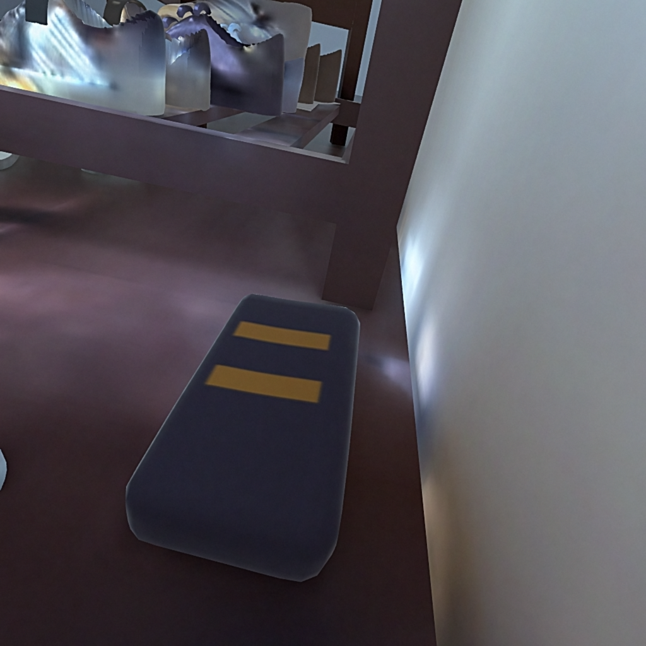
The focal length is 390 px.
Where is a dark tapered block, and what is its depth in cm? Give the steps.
Pixel: (258, 442)
Endpoints: (165, 419), (349, 448)
Size in the image = sqrt((349 - 165)^2 + (448 - 419)^2) = 186 px
Actual size: about 8.5 cm
Depth = focal length * actual size / size in the image = 390 * 8.5 / 186 = 17.8 cm
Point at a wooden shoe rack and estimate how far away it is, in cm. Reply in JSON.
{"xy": [276, 150], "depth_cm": 29.5}
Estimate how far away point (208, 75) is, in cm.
43.8
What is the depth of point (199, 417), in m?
0.177
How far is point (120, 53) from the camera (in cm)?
33.6
